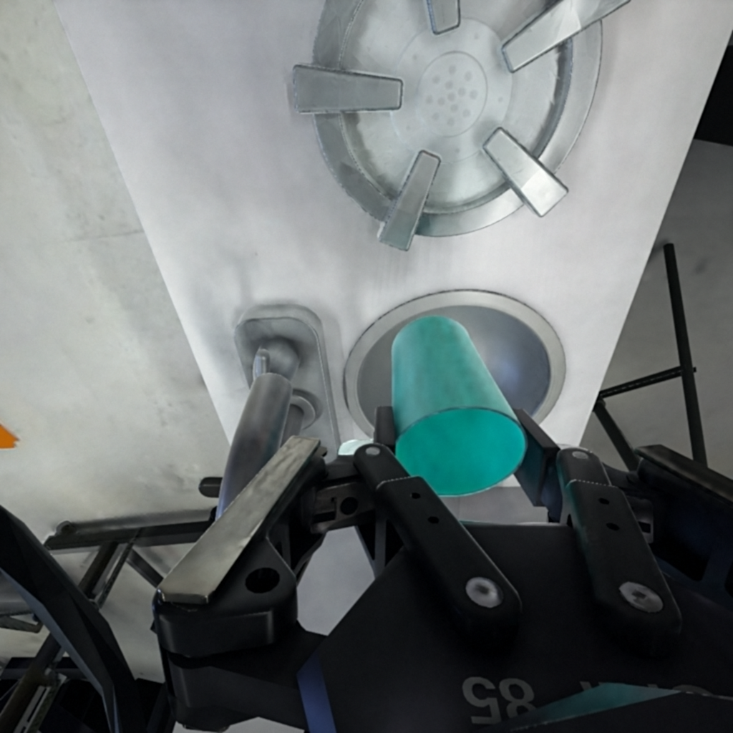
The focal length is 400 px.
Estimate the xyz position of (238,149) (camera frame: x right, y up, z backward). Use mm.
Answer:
(-68, 115, -210)

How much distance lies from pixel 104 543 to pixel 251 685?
1410mm

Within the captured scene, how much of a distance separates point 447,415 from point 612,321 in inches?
6.22

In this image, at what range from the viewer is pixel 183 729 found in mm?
248

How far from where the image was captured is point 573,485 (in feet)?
0.319

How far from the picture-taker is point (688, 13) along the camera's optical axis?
17.3 cm

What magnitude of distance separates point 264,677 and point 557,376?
0.276 meters

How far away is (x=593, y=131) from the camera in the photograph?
20.0 centimetres

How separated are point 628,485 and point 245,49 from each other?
23.5 centimetres

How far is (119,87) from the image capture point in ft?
0.639

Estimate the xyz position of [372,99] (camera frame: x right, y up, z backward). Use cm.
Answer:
(0.3, 11.7, -17.4)

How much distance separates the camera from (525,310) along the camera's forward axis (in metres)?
0.258

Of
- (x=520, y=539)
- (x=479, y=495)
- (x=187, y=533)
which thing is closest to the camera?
(x=520, y=539)

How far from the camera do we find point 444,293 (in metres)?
0.253

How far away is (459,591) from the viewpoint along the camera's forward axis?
65 mm

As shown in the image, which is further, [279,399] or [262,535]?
[279,399]

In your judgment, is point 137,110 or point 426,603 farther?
point 137,110
